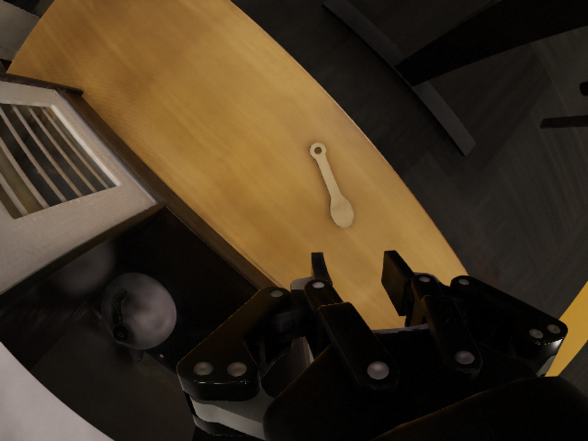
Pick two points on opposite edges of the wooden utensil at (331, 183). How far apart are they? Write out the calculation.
Real size ≈ 15.6 cm
Opposite edges: (318, 142), (346, 226)
Apparent size = √((346 - 318)² + (226 - 142)²) = 89 px
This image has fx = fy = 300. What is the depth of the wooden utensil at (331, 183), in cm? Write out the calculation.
Depth = focal length × real size / apparent size = 300 × 15.6 / 89 = 52.6 cm
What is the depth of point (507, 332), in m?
0.10
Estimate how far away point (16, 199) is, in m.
0.19
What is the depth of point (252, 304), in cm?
10.8
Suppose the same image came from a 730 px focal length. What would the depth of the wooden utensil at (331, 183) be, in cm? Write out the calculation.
Depth = focal length × real size / apparent size = 730 × 15.6 / 89 = 128.0 cm
